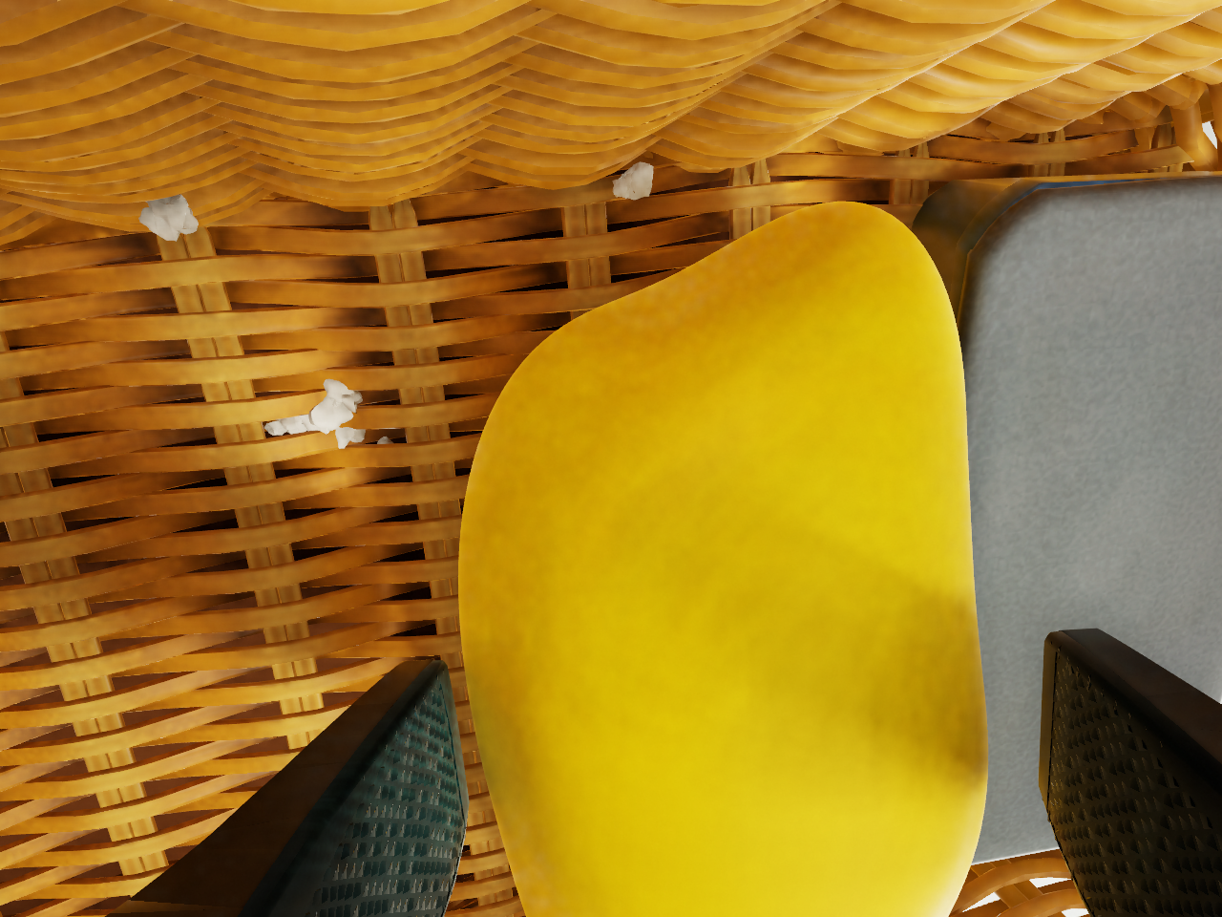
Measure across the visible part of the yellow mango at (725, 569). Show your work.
Physical size ≈ 5.3 cm
Opposite edges: (458, 587), (972, 553)
Apparent size = √((972 - 458)² + (587 - 553)²) = 515 px
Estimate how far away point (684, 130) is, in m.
0.109
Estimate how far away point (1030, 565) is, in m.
0.130
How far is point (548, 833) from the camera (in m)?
0.100
